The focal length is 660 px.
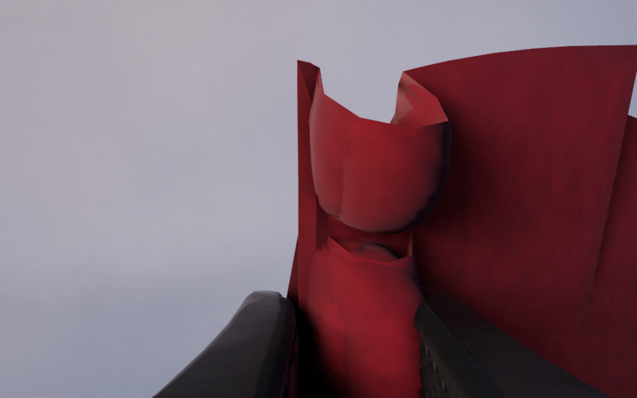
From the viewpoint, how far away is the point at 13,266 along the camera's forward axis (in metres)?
0.37

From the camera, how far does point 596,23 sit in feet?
1.23

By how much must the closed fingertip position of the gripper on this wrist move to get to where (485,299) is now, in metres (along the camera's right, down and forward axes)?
(0.020, -0.006, 0.004)

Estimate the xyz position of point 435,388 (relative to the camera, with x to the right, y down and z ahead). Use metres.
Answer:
(0.012, 0.020, 0.068)

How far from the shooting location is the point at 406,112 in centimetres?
8.2

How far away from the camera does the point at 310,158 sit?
0.267 feet

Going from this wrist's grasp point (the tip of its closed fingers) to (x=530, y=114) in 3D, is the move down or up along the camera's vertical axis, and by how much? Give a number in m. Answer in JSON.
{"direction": "up", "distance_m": 0.033}

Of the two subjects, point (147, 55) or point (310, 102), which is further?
point (147, 55)

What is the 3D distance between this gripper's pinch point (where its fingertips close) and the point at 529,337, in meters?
0.03

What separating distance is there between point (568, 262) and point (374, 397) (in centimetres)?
4.4

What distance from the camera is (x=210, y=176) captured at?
369mm

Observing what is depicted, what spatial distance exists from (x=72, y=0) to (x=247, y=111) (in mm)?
101

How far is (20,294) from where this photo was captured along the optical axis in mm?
380

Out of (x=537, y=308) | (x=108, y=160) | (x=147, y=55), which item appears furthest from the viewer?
(x=108, y=160)

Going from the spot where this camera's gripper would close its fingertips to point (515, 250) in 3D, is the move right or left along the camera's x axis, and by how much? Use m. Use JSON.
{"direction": "right", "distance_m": 0.025}

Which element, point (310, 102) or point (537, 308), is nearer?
point (310, 102)

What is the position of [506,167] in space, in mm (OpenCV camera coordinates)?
(26, -4, 91)

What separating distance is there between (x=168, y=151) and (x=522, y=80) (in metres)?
0.29

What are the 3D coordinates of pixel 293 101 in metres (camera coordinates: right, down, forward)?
(-0.013, -0.053, 0.357)

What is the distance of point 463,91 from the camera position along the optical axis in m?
0.09

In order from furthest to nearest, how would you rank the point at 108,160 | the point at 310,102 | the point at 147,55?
the point at 108,160 → the point at 147,55 → the point at 310,102

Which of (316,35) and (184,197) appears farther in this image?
(184,197)

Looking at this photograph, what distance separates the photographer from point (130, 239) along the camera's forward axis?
1.239 ft

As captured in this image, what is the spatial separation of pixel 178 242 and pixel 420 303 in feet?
1.06

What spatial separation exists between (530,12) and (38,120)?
267 millimetres

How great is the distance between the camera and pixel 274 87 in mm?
350
